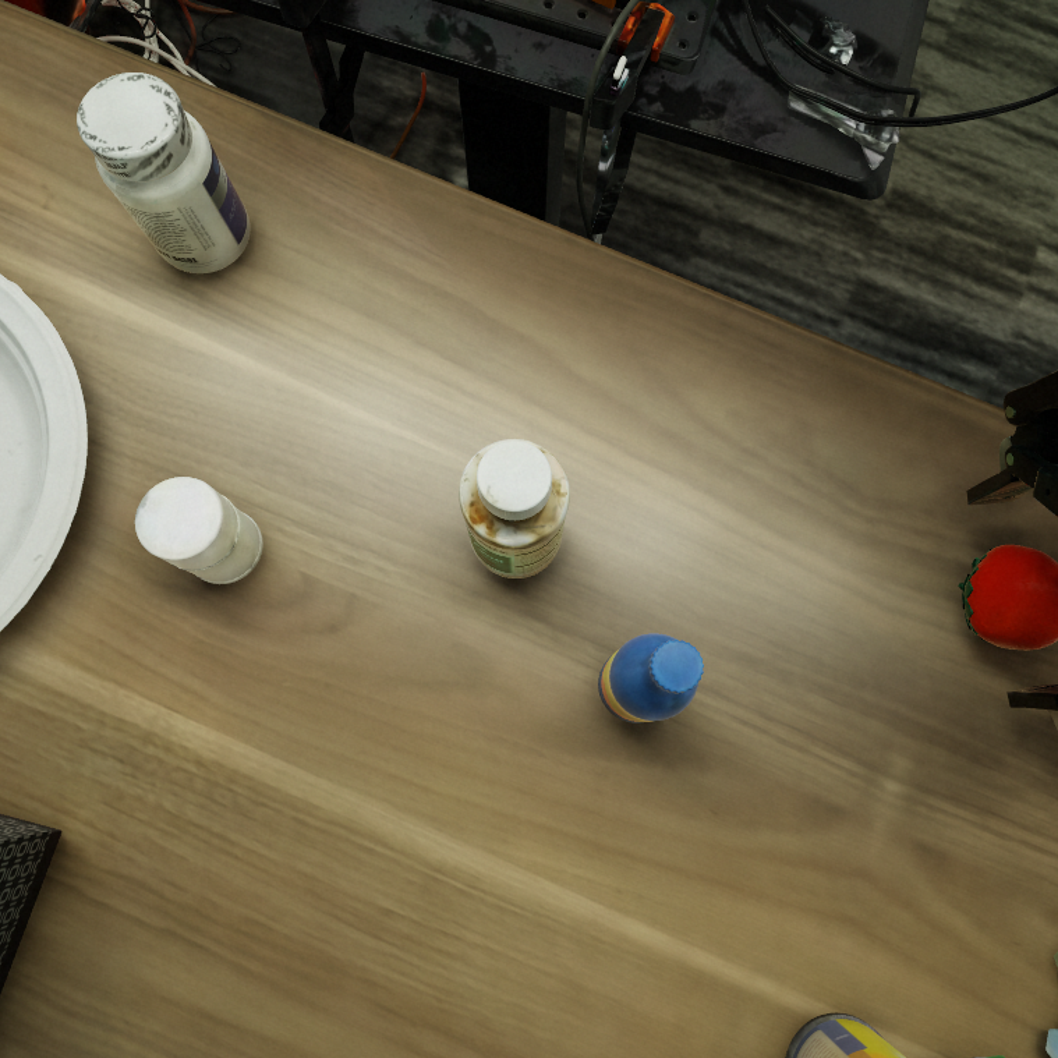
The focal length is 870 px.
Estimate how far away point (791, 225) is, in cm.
165.0
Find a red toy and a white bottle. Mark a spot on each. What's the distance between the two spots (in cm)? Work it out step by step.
Red toy: at (1025, 608), depth ≈ 35.7 cm
White bottle: at (190, 233), depth ≈ 38.3 cm
Difference in the image plane ≈ 39.2 cm
Depth difference = 38.3 - 35.7 = 2.6 cm
Total distance = sqrt(difference in the image plane^2 + depth difference^2) = sqrt(39.2^2 + 2.6^2) = 39.3 cm
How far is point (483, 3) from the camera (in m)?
0.634
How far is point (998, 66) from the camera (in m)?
1.755
